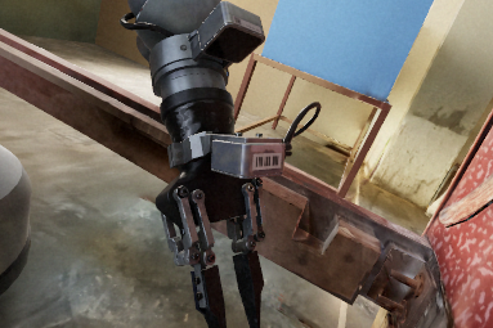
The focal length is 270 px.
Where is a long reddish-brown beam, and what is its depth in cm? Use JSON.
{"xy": [110, 126], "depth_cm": 47.5}
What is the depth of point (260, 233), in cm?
23.7
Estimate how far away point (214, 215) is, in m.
0.22
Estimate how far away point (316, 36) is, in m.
1.16
